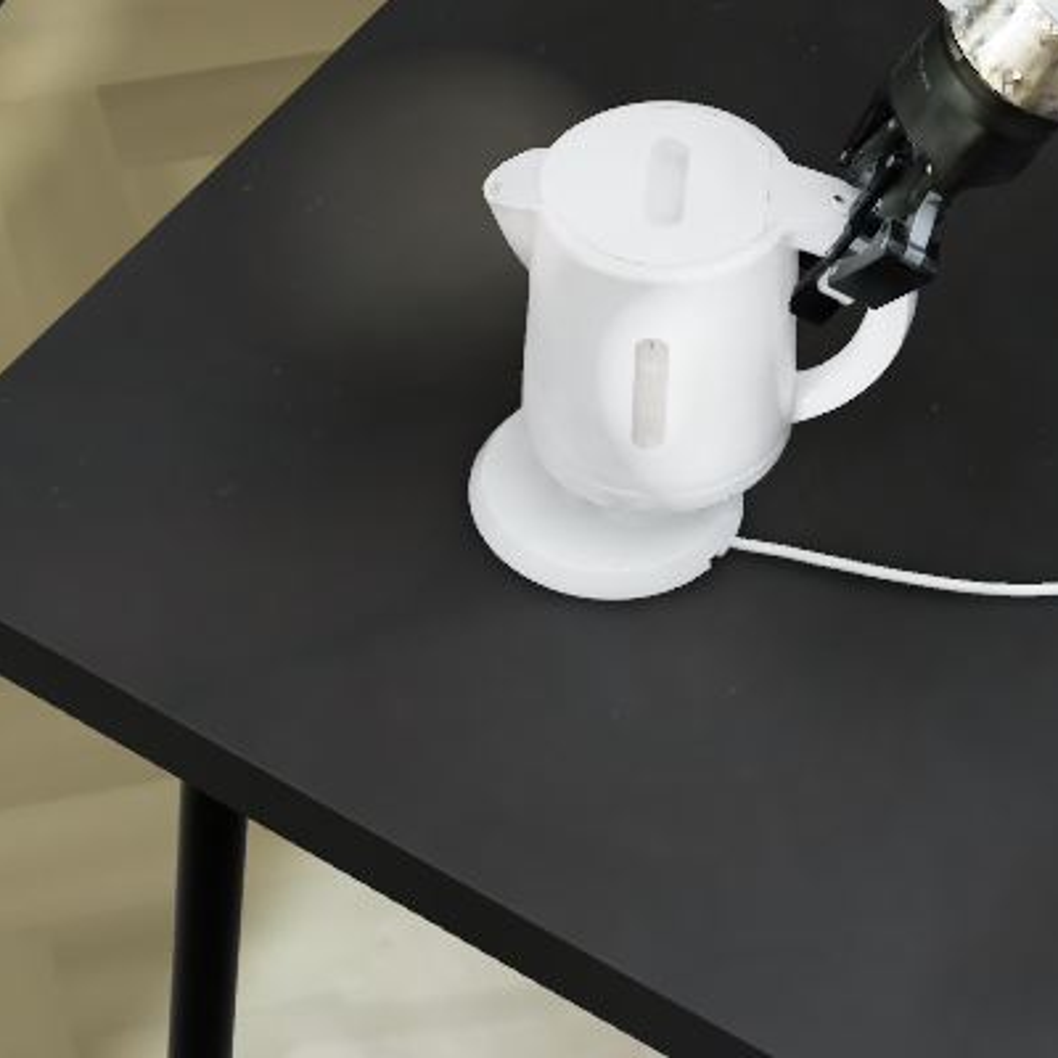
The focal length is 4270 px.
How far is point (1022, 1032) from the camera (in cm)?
192.6
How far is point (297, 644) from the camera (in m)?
2.069
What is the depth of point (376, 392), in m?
2.179
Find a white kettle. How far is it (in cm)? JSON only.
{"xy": [646, 257], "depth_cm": 194.9}
